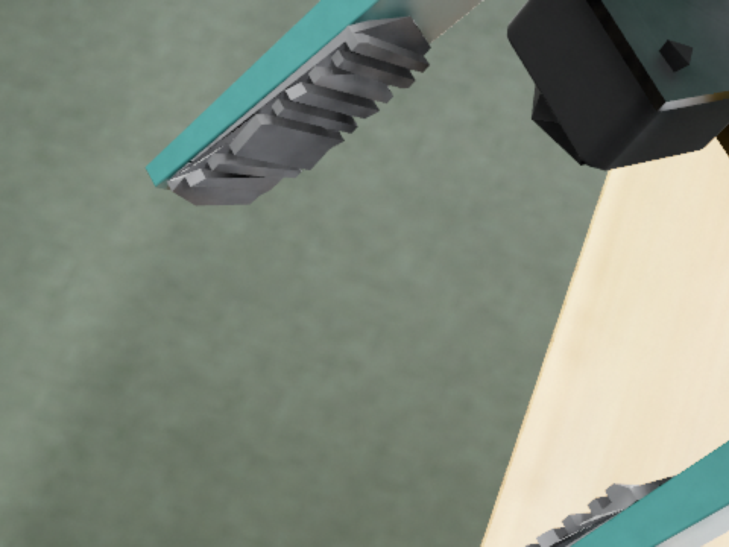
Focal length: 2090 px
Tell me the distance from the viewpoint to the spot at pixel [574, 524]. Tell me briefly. From the lens, the spot at pixel [574, 524] is about 0.299 m away.
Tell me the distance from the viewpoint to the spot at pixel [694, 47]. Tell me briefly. From the lens, the spot at pixel [694, 47] is about 0.257 m away.
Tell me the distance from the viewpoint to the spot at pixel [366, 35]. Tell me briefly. From the lens, the spot at pixel [366, 35] is about 0.325 m away.
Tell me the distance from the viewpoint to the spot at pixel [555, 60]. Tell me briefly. From the lens, the spot at pixel [555, 60] is about 0.264 m away.
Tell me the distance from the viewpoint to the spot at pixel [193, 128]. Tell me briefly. From the lens, the spot at pixel [193, 128] is about 0.336 m away.
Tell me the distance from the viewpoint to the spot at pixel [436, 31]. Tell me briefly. From the lens, the spot at pixel [436, 31] is about 0.340 m away.
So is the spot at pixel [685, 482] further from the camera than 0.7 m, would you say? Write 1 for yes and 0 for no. 0
